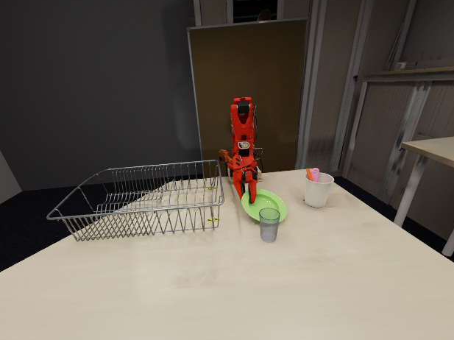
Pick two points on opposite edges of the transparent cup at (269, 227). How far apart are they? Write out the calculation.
Real span ≈ 7.8 cm
Edges: (269, 208), (269, 242)
Span in the image = 242 − 208 = 34 px
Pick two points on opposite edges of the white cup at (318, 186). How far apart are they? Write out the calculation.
Real span ≈ 10.3 cm
Edges: (317, 207), (319, 172)
Span in the image = √((319 − 317)² + (207 − 172)²) = 35 px
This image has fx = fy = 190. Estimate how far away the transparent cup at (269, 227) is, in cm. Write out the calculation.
Distance = focal length × real span / span in the image = 190 × 7.8 / 34 = 43.6 cm
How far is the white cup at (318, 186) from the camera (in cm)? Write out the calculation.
Distance = focal length × real span / span in the image = 190 × 10.3 / 35 = 55.9 cm
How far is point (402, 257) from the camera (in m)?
0.38
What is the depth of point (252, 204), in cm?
55.3
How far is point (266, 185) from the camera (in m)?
0.69
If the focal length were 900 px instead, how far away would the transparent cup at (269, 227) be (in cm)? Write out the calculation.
Distance = focal length × real span / span in the image = 900 × 7.8 / 34 = 206.5 cm
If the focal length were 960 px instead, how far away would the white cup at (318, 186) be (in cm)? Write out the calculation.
Distance = focal length × real span / span in the image = 960 × 10.3 / 35 = 282.5 cm
